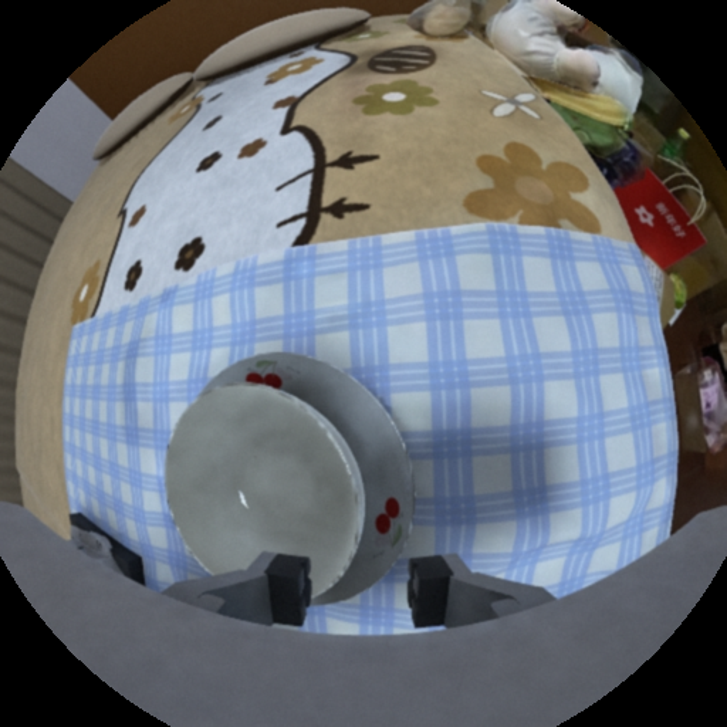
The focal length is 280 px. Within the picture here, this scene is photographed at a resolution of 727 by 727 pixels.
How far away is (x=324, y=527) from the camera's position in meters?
0.173

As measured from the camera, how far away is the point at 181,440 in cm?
16.2

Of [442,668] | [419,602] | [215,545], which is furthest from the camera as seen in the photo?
[215,545]

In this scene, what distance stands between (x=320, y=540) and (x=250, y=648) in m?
0.172

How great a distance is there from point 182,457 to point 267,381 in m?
0.088

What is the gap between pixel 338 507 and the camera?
0.568ft

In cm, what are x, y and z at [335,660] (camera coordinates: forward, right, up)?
(2.1, -0.3, -3.6)

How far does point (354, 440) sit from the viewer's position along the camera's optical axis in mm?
192

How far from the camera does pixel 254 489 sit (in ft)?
0.628

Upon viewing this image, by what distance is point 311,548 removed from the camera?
16.6cm

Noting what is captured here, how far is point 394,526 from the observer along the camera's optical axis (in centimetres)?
16.2

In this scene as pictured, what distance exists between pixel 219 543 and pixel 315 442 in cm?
10.9

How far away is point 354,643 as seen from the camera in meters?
0.025

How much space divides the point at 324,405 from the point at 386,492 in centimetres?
7.5

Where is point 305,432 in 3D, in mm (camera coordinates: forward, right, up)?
(188, -39, -47)

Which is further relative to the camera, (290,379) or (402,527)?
(290,379)

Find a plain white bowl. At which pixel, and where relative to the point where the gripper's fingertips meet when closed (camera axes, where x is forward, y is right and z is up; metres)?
(287, 476), offset (0.118, -0.054, -0.015)

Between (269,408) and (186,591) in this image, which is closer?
(186,591)
